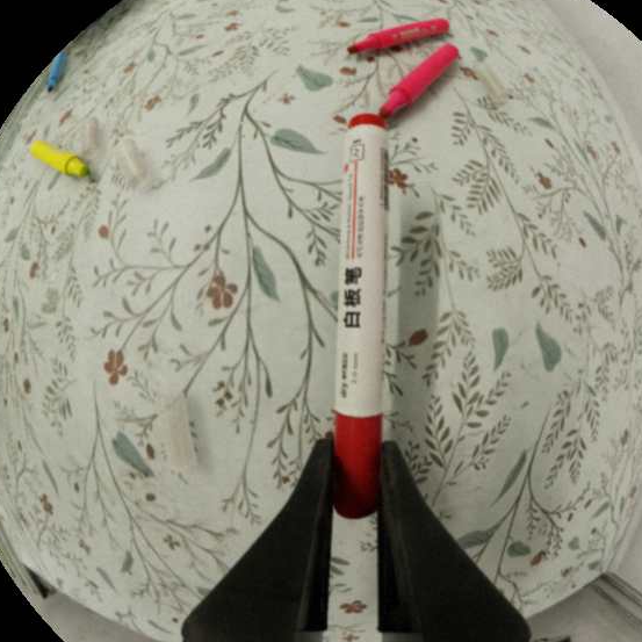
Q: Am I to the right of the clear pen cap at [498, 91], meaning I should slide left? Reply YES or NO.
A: NO
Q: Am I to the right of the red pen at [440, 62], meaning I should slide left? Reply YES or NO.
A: NO
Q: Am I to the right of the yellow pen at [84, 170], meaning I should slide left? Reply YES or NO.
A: YES
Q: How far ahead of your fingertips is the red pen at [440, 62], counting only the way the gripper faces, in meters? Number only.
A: 0.149
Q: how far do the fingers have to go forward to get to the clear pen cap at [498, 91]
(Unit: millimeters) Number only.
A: 147
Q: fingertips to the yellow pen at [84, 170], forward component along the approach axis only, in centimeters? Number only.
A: 8.0
